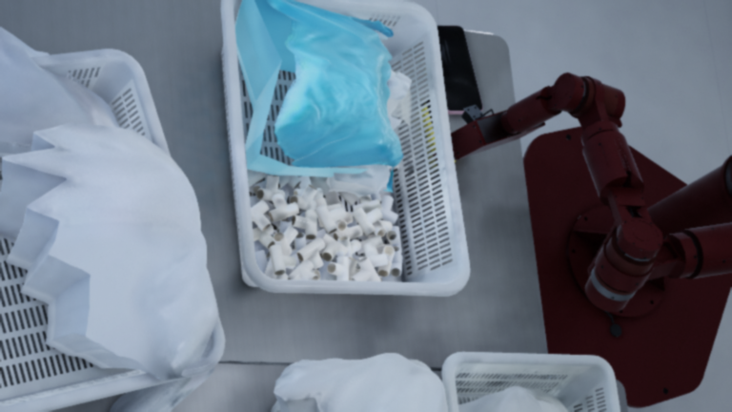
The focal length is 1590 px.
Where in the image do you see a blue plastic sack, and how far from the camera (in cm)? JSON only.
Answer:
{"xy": [346, 72], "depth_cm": 236.4}

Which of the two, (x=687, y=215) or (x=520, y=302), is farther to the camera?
(x=687, y=215)

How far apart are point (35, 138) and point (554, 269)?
146.6 centimetres

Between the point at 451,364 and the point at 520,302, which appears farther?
the point at 520,302

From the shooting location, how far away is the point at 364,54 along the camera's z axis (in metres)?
2.40

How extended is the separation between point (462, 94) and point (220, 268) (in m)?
0.56

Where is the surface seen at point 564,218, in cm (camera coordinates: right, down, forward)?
(42.2, 2.7, 338.4)

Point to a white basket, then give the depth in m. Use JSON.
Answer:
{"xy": [32, 401], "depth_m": 2.066}

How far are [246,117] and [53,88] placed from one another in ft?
1.25

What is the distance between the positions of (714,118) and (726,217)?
1020mm

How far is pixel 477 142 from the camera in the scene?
2486 mm

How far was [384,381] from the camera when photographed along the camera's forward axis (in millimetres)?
2284

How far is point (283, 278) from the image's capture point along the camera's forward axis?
2392 millimetres

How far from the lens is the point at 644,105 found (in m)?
3.90

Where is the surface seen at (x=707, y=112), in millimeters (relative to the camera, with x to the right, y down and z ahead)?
(856, -235, 3989)

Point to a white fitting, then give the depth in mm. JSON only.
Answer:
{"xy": [327, 216], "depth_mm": 2449}

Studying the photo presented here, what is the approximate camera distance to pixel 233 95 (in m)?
2.36

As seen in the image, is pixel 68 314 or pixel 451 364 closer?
pixel 68 314

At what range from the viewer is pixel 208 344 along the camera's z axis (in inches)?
87.33

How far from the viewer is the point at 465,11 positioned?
3.76m
